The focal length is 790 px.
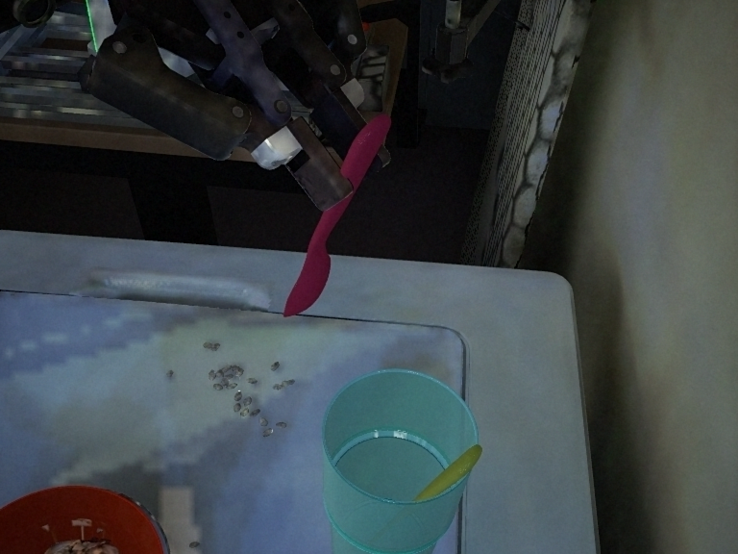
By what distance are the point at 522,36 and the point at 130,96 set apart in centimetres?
85.0

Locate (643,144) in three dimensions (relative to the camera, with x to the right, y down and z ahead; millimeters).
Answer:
(244, -118, 706)

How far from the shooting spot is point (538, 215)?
1374 millimetres

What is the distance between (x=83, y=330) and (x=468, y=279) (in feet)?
1.100

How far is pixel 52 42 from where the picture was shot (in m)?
1.160

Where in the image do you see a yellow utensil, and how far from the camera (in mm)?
(451,473), 398 mm

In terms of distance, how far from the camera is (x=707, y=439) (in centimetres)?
48.9

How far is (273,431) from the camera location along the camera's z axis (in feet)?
1.937

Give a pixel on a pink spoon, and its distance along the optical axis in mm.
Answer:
[357,156], 312 mm

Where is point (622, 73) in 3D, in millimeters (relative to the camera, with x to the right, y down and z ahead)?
(261, -209, 817)

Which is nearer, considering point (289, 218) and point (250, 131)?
point (250, 131)

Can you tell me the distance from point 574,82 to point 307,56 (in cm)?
87.0

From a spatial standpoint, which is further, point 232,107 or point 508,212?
point 508,212

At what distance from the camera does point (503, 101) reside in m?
1.165

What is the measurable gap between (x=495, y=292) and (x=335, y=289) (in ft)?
0.464

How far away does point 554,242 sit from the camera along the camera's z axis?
1165 mm

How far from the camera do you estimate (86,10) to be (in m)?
1.066

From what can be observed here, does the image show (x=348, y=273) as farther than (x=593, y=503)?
Yes

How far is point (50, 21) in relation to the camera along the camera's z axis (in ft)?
3.764
